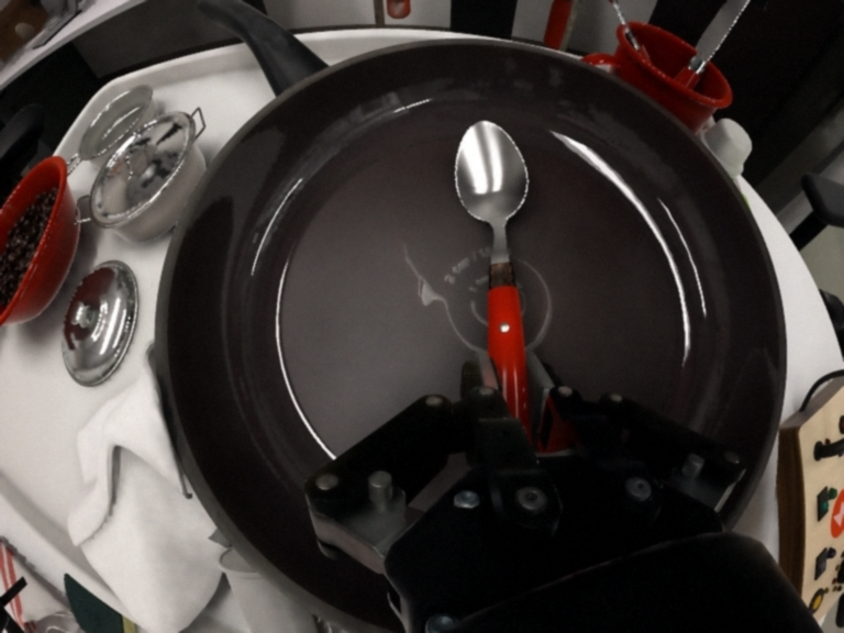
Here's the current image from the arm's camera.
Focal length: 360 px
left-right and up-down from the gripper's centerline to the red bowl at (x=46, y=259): 30.9 cm to the left, then 6.5 cm up.
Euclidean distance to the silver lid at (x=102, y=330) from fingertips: 24.9 cm.
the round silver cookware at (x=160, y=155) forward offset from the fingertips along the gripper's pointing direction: 5.1 cm.
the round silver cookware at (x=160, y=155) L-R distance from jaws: 21.3 cm to the left.
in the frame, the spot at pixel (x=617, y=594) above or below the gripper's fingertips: Below.
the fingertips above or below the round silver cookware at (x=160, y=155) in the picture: Below.
